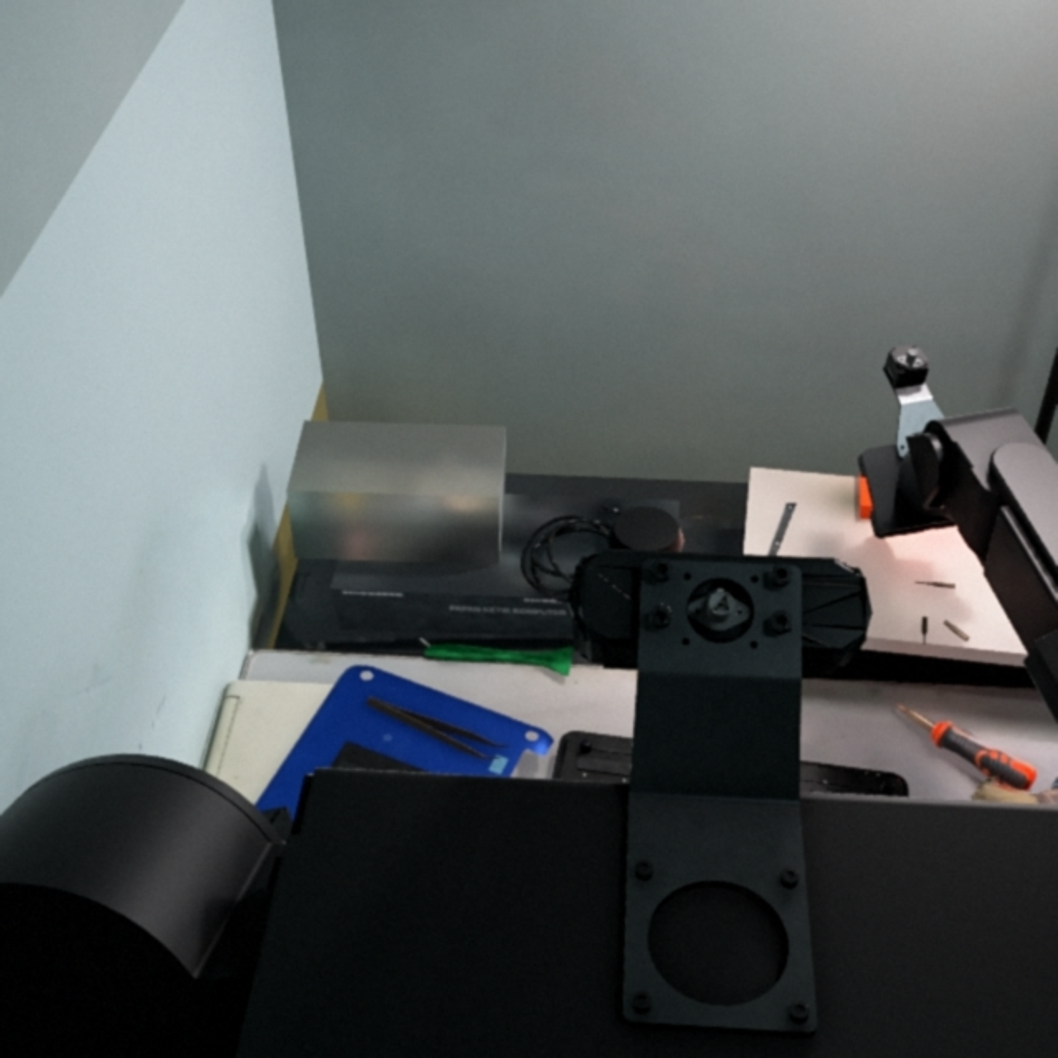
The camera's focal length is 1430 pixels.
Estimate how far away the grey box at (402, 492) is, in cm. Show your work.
Physical span ≈ 17.6 cm
Edges: (286, 489), (504, 495)
Apparent span = √((504 − 286)² + (495 − 489)²) = 218 px
Depth = focal length × physical span / apparent span = 1430 × 17.6 / 218 = 115.4 cm
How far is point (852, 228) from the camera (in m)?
1.31
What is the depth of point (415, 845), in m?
0.43
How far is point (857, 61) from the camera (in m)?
1.21
